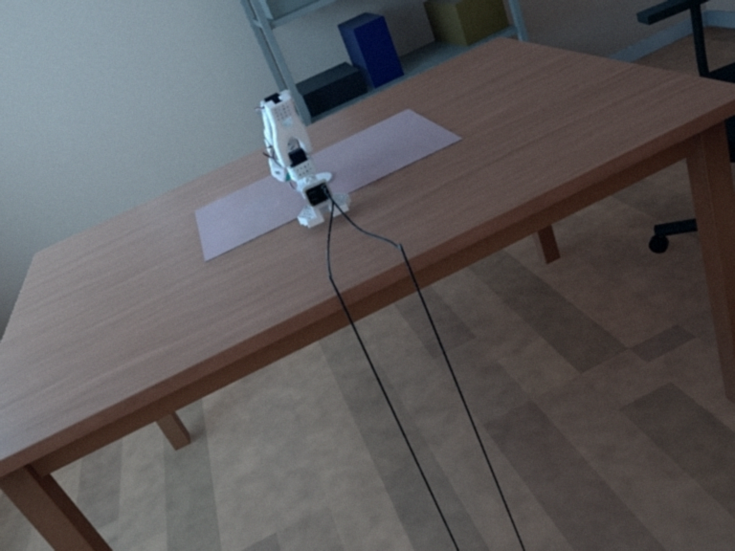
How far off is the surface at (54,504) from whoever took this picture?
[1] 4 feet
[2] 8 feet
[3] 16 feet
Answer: 1
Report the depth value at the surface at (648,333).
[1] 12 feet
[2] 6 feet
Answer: 2
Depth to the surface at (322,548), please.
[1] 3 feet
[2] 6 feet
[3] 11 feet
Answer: 2
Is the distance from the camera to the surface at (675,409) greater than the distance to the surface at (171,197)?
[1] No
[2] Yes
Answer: 1
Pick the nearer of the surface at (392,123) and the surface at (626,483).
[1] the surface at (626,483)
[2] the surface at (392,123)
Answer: 1
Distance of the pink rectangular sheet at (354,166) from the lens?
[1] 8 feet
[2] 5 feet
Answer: 2
